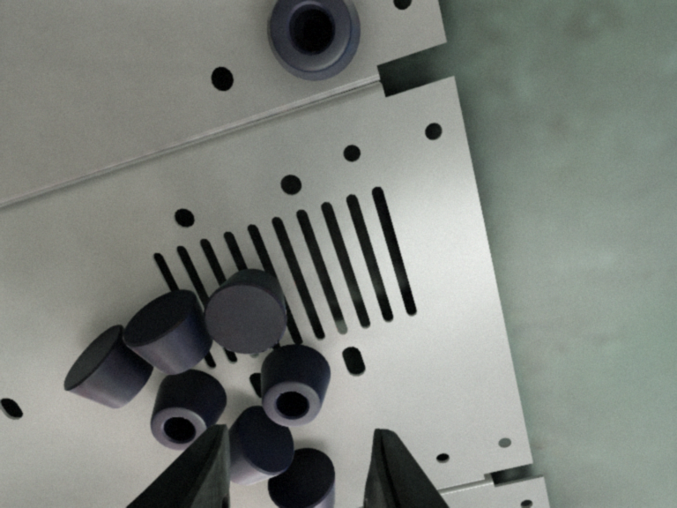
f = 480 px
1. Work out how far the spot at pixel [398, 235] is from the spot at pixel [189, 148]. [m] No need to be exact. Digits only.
0.05
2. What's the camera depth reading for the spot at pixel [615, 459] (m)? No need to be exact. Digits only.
0.15
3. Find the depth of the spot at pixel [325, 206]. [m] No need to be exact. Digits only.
0.12
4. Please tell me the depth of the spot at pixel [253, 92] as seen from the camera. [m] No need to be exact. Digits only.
0.10
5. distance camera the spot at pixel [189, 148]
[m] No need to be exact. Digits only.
0.10
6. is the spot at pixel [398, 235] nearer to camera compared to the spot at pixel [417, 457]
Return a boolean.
true
